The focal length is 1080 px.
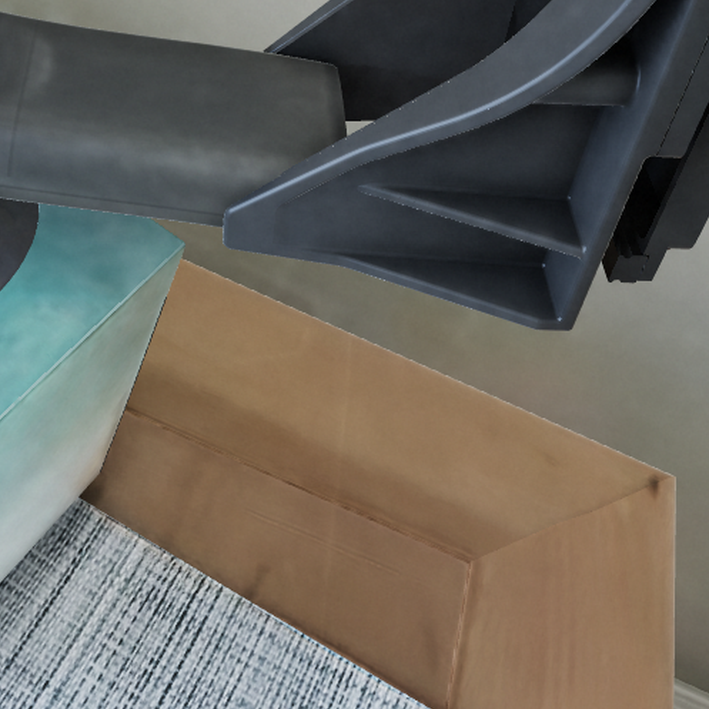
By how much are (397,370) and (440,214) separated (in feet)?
0.75

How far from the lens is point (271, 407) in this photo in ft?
1.39

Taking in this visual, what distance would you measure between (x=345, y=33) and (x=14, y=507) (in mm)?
155

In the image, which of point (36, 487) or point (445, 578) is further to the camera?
point (445, 578)

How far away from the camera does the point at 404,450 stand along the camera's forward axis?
0.43m

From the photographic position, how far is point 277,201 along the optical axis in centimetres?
23.4

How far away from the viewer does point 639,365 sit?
2.704ft

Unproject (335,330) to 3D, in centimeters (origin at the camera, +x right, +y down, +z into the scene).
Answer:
(-0.8, -1.1, 45.9)

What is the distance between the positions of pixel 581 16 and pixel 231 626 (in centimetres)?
24.6

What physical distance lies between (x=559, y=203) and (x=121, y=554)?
0.21 m

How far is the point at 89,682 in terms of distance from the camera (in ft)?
1.11

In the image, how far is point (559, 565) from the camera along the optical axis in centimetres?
43.2

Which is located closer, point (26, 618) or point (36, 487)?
point (36, 487)

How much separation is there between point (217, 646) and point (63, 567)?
57mm

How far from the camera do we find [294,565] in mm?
391

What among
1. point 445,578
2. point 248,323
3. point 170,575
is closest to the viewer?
point 170,575

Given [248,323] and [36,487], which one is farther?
[248,323]

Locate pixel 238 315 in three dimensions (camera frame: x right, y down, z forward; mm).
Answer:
(-48, -16, 443)

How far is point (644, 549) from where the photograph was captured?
45.1 centimetres

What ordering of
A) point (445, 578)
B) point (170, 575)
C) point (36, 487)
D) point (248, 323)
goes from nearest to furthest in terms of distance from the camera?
1. point (36, 487)
2. point (170, 575)
3. point (445, 578)
4. point (248, 323)

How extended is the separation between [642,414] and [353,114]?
24.85 inches

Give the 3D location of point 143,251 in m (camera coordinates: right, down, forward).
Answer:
(-0.055, -0.027, 0.275)

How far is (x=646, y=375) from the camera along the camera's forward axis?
32.68 inches
